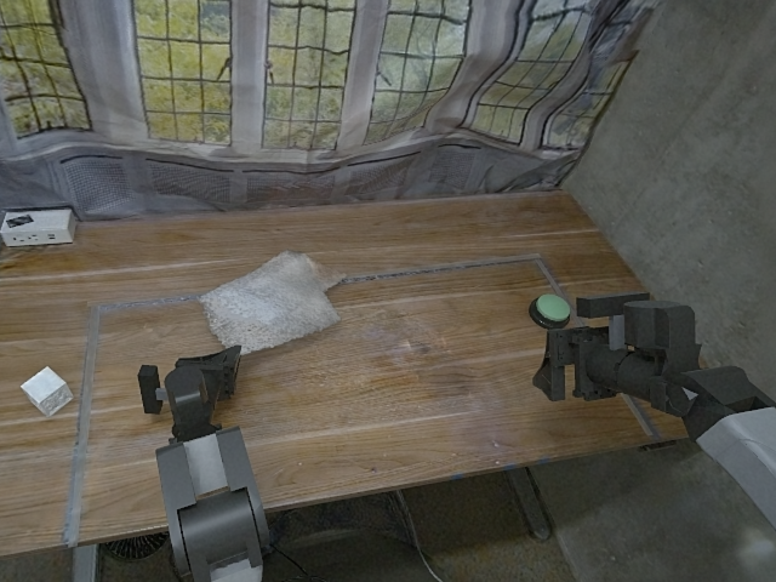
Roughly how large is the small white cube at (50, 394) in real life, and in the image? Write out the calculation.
Physical span ≈ 7.1 cm
Edges: (35, 375), (60, 407)
Apparent span = √((60 - 35)² + (407 - 375)²) = 41 px
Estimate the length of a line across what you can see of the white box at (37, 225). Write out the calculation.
Physical span ≈ 8.1 cm
Edges: (37, 211), (39, 246)
Apparent span = √((39 - 37)² + (246 - 211)²) = 35 px
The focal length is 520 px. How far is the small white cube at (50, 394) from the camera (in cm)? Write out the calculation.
Distance = focal length · physical span / apparent span = 520 · 7.1 / 41 = 90.0 cm
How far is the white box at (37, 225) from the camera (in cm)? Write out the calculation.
Distance = focal length · physical span / apparent span = 520 · 8.1 / 35 = 120.3 cm
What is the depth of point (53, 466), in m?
0.86
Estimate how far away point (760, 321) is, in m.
1.01
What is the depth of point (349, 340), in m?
1.07
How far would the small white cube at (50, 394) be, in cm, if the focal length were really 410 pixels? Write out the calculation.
Distance = focal length · physical span / apparent span = 410 · 7.1 / 41 = 71.0 cm
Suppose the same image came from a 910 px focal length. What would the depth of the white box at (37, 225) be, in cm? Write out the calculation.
Distance = focal length · physical span / apparent span = 910 · 8.1 / 35 = 210.6 cm
